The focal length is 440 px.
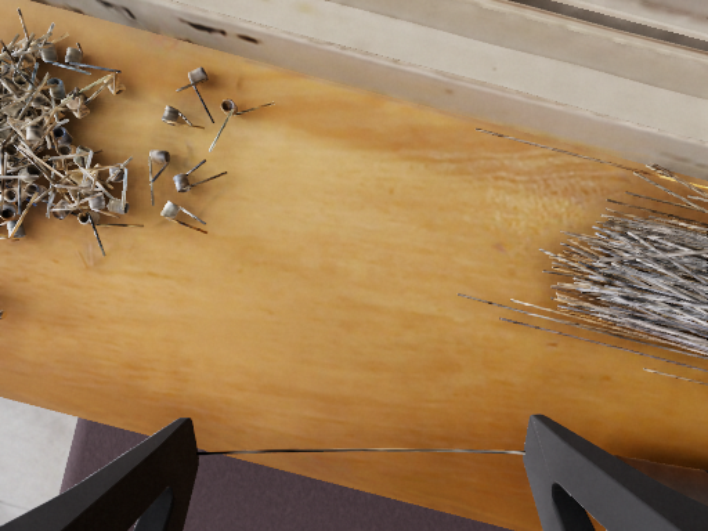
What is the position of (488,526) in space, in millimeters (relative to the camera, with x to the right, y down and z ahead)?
(99, 192, 324)

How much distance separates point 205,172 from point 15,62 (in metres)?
0.060

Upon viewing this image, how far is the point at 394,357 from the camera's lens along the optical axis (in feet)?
0.447

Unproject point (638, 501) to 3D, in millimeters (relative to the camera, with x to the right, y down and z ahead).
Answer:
(42, 35, 66)

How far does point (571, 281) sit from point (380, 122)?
76 millimetres

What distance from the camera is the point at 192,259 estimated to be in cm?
13.6

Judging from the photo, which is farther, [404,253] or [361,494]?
[361,494]

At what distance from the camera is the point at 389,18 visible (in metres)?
0.133

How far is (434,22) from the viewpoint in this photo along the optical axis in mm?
129

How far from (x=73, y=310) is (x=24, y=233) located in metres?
0.027

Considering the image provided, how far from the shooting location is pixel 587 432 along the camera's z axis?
0.136 m

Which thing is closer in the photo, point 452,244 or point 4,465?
point 452,244

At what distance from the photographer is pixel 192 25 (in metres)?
0.123

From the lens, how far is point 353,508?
1.065 feet

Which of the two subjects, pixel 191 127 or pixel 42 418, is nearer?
pixel 191 127

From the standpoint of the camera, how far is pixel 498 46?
0.133 metres

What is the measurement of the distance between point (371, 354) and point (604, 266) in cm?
7.3
